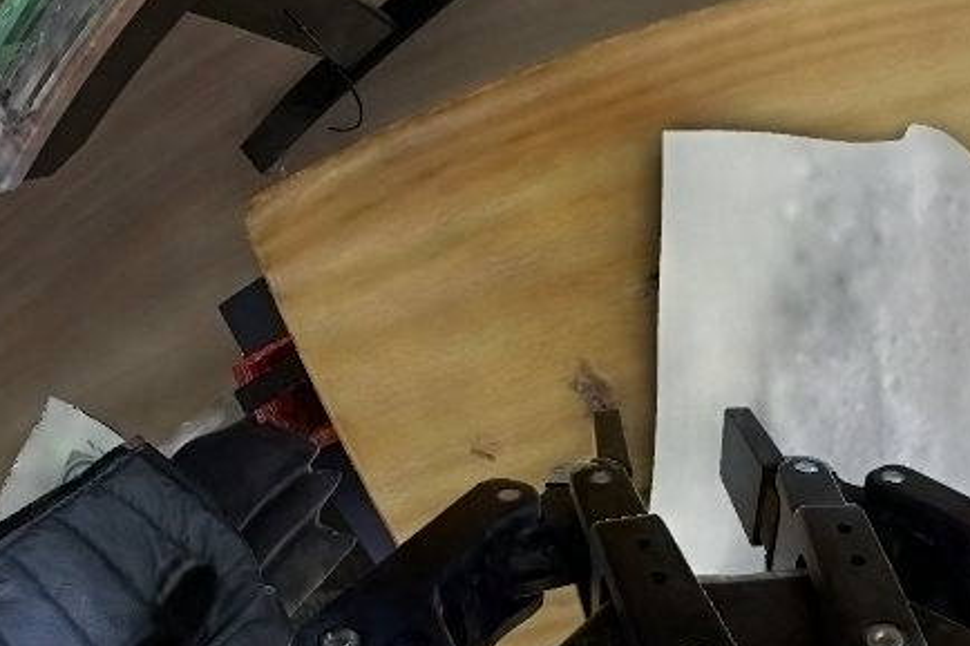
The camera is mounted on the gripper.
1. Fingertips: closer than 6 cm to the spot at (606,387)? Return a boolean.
True
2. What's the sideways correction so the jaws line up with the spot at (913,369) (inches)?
Should be 3.3 in to the right.
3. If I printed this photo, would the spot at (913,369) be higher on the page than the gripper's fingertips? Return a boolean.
True.
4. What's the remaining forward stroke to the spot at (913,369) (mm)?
19 mm in the pointing direction.
